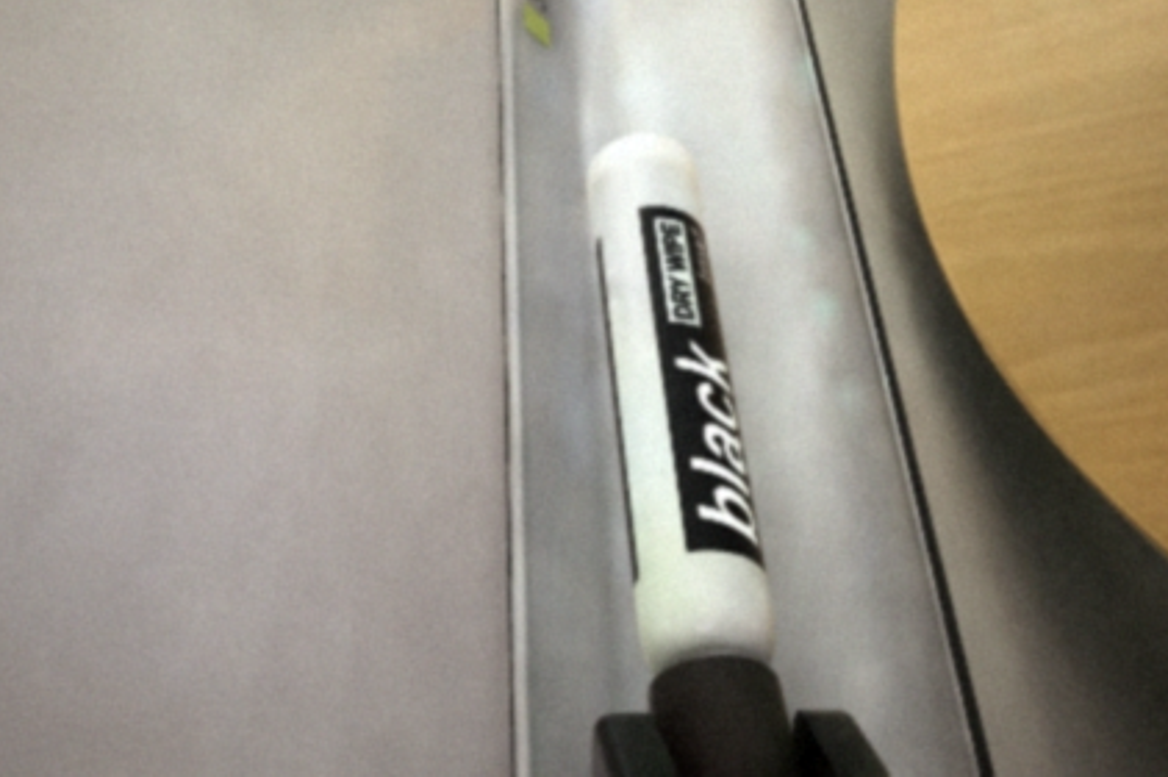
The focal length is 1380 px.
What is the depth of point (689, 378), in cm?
19.0
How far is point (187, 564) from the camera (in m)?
0.166
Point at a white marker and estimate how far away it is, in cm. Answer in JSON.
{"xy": [708, 542], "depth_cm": 17.1}
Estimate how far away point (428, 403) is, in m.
0.219
